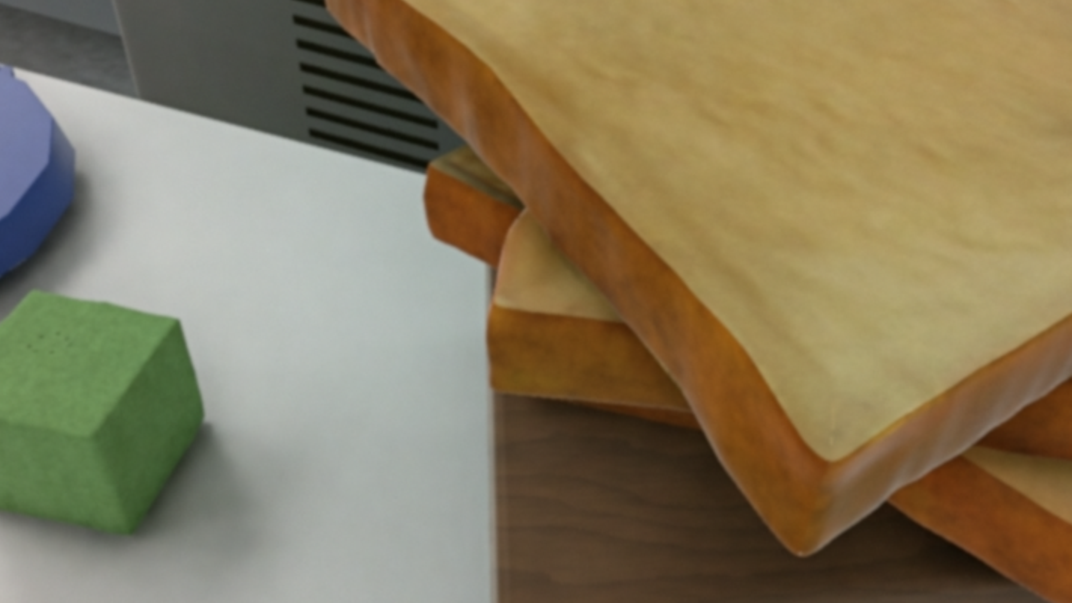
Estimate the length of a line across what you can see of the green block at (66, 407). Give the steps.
Actual size ~ 4.7 cm
Opposite edges: (44, 518), (88, 300)
Apparent size = sqrt((88 - 44)**2 + (518 - 300)**2) = 222 px
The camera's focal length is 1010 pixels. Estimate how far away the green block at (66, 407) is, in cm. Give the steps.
Depth = focal length * actual size / apparent size = 1010 * 4.7 / 222 = 21.4 cm
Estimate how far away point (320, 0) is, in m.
0.667
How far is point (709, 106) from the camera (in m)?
0.126
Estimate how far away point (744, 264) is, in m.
0.105
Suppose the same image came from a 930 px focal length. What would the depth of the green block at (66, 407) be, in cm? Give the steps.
Depth = focal length * actual size / apparent size = 930 * 4.7 / 222 = 19.7 cm
